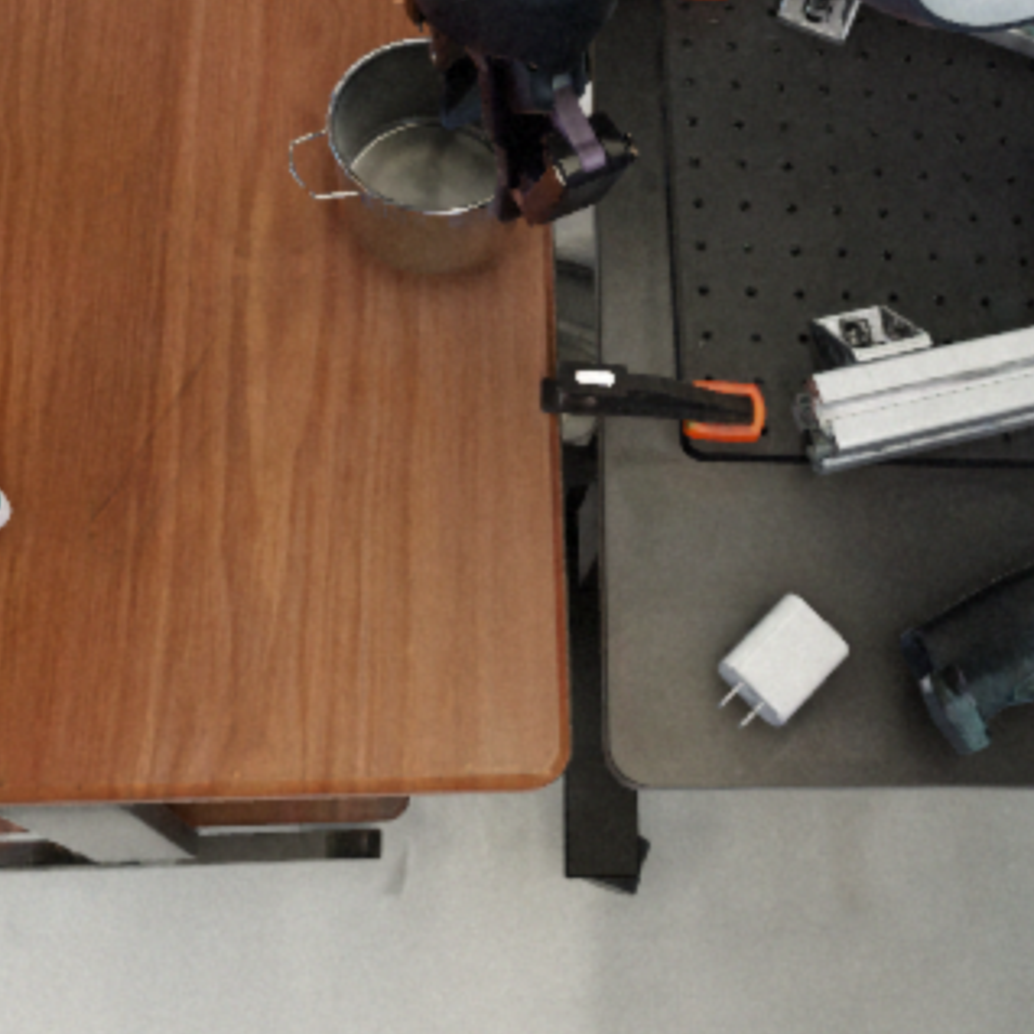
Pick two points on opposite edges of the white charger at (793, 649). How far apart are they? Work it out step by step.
Real span ≈ 5.2 cm
Edge pixels: (744, 701), (822, 619)
Span in pixels = √((822 − 744)² + (701 − 619)²) = 113 px
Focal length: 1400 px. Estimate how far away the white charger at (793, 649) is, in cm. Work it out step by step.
Depth = focal length × real span ÷ span in pixels = 1400 × 5.2 ÷ 113 = 64.4 cm
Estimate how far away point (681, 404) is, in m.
0.672
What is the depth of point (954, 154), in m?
0.772
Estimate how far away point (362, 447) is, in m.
0.650
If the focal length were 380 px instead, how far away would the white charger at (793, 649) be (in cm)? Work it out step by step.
Depth = focal length × real span ÷ span in pixels = 380 × 5.2 ÷ 113 = 17.5 cm
